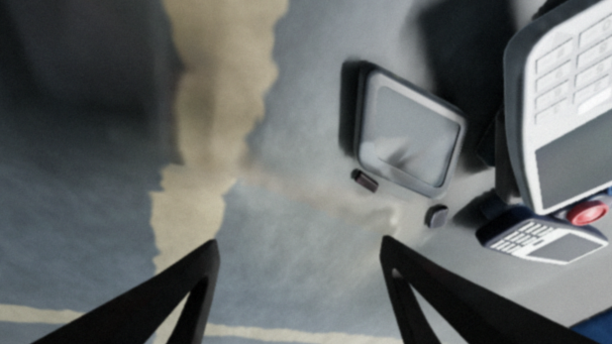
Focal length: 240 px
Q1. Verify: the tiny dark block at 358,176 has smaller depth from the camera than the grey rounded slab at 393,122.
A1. no

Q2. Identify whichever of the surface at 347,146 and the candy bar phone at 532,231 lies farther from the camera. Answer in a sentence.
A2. My answer is the candy bar phone at 532,231.

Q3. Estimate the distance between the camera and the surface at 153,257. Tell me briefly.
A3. Looks like 26.4 centimetres.

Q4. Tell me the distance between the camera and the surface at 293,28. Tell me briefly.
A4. Roughly 13.1 centimetres.

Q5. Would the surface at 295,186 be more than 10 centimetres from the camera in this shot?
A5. yes

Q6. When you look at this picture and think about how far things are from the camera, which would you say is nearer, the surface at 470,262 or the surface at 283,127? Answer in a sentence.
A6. The surface at 283,127 is closest.

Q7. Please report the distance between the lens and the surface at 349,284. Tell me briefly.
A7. About 32.3 centimetres from the camera.

